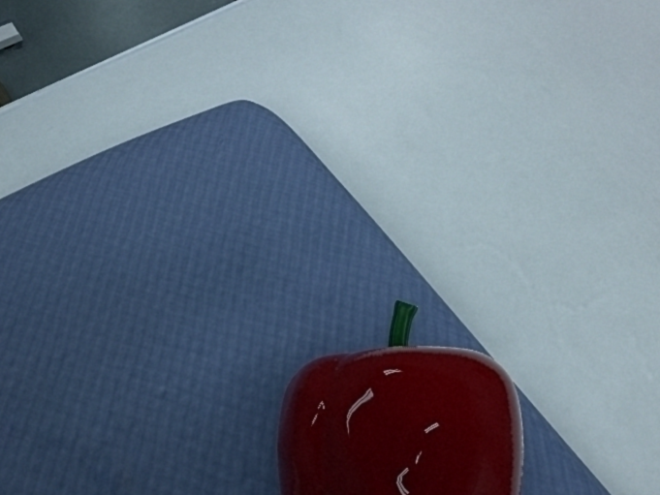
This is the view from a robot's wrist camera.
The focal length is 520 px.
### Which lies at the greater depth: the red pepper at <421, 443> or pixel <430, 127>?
Pixel <430, 127>.

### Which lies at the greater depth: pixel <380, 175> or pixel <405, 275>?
Pixel <380, 175>.

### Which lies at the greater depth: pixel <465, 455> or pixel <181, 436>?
Pixel <181, 436>.

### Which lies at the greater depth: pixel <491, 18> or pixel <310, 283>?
Pixel <491, 18>.

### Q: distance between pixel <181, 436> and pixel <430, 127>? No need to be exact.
9 in.

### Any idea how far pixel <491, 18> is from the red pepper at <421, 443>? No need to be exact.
14 in.

